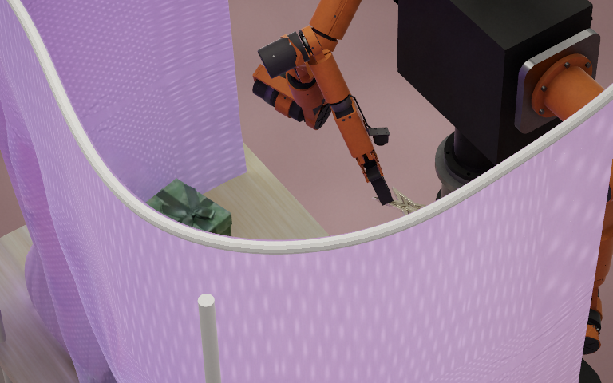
Please tell me the depth of the surface at x=131, y=209 as seen from the camera. In meters, please. Return JSON.
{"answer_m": 2.53}
Has the surface at x=408, y=13 got more than 5 m of space between it and the camera? Return JSON.
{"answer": false}
The surface at x=454, y=28 and the surface at x=505, y=168: which of them is farther from the lens? Return JSON.
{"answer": "surface at x=454, y=28"}
Which is nearer in depth, the surface at x=189, y=208 or the surface at x=532, y=56? Return JSON.
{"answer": "surface at x=532, y=56"}
Distance of the surface at x=520, y=8 from the lens (meters)? Return JSON.
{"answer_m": 3.21}
